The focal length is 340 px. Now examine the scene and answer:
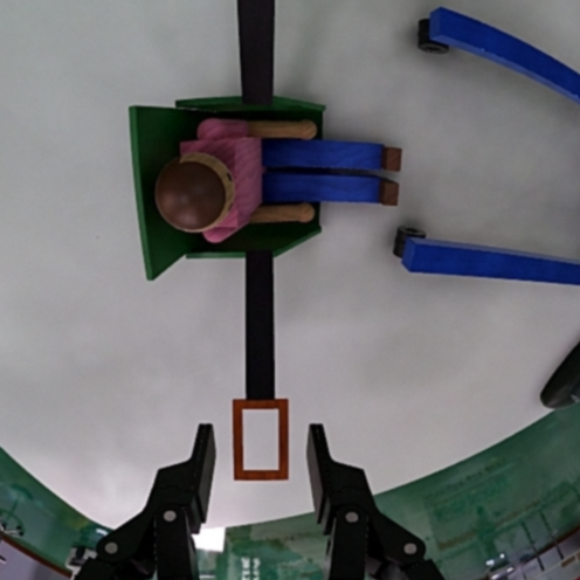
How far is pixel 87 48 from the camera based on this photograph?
131mm

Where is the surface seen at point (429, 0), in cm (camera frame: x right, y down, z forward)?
(8.7, -16.8, 13.3)

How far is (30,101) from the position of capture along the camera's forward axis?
13.8cm

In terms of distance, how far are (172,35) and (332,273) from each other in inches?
6.68

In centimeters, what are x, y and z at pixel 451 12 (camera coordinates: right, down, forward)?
(8.2, -13.3, 11.0)

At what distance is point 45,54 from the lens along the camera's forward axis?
12.6 cm

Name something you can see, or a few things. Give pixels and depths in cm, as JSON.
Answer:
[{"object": "doll", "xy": [223, 191], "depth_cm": 9.8}]

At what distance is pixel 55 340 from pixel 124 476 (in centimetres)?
19.0

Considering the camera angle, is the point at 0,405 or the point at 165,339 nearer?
the point at 165,339

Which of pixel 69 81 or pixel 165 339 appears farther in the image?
pixel 165 339

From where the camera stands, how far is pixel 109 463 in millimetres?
290

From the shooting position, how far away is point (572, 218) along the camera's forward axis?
7.96 inches

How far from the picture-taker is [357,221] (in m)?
0.19

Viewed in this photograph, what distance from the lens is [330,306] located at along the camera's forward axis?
219mm

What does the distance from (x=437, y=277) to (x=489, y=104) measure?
12.2cm

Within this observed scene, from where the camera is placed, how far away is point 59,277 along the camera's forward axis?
0.633 ft

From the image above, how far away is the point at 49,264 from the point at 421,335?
27.2 centimetres

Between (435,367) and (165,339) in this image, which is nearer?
(165,339)
